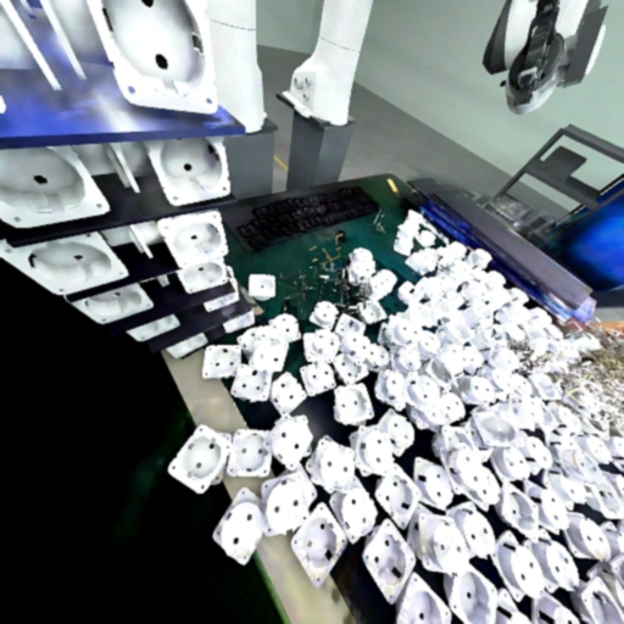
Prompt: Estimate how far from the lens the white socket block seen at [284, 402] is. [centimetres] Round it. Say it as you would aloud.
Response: Twenty-seven centimetres.

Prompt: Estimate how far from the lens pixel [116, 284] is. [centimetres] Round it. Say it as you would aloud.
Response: Sixteen centimetres.

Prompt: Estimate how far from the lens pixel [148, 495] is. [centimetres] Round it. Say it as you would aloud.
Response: Twenty-two centimetres.

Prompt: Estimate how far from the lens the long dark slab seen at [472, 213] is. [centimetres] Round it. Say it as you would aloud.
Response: Fifty-eight centimetres.

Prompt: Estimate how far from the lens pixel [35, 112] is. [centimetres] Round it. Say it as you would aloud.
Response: Nine centimetres.

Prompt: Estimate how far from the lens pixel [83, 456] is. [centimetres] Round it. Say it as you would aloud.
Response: Twenty-two centimetres.

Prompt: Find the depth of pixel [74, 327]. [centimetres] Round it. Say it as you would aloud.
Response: Twenty-eight centimetres.

